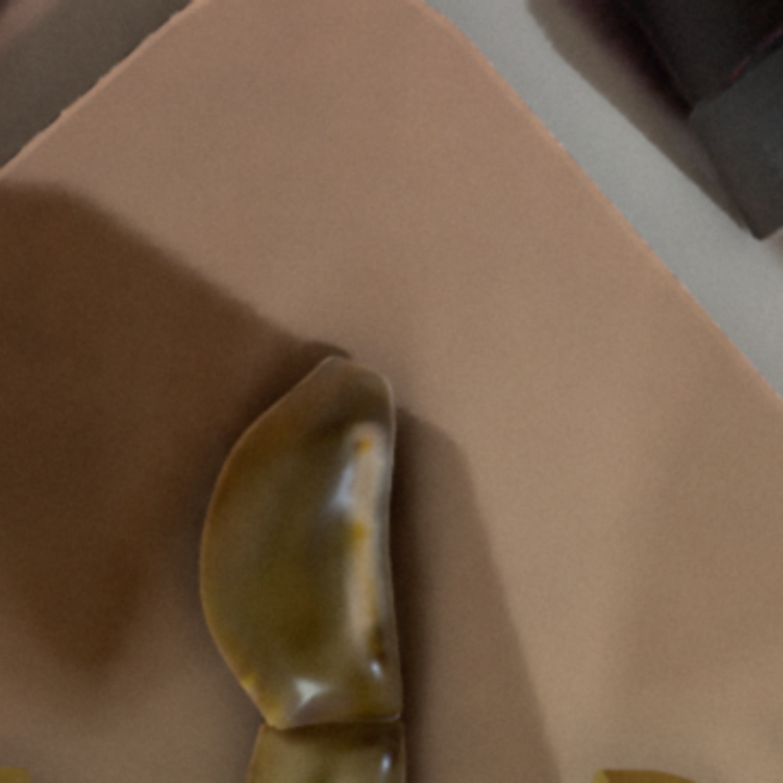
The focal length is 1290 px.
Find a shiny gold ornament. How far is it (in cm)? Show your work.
Position in the image: (325, 703)
Edges: (200, 574), (391, 569)
Span in pixels = √((391 - 200)² + (574 - 569)²) = 191 px
True span ≈ 1.5 cm
Depth = focal length × true span / span in pixels = 1290 × 1.5 / 191 = 10.1 cm
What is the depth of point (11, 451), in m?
0.103
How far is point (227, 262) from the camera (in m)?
0.103
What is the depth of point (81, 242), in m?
0.103
